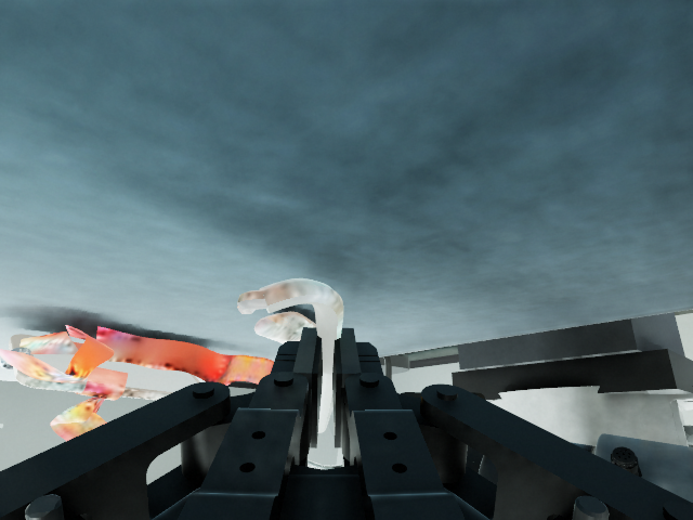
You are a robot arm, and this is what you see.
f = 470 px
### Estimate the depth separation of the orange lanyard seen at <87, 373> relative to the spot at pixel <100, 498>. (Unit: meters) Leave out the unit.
0.134

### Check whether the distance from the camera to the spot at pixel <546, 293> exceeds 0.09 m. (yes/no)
Yes.

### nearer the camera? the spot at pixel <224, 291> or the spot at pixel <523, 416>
spot at pixel <224, 291>

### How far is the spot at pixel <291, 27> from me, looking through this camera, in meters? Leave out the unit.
0.068

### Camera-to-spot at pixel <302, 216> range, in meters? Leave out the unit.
0.125

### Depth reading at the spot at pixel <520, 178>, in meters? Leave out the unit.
0.106

